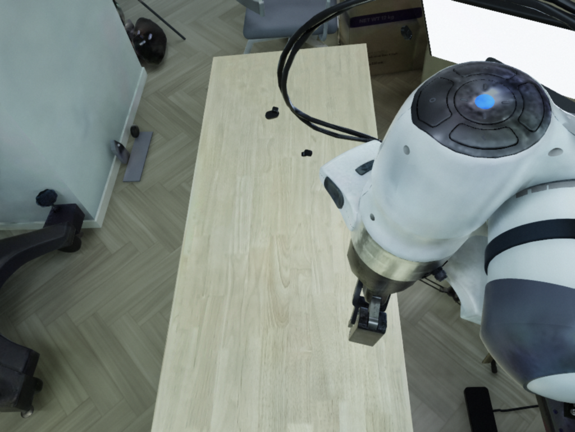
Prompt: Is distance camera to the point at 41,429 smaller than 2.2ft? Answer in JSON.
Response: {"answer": false}

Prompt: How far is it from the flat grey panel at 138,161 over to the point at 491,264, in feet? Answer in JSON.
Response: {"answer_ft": 7.1}

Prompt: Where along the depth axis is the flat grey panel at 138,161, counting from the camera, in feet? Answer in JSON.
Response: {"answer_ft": 7.5}

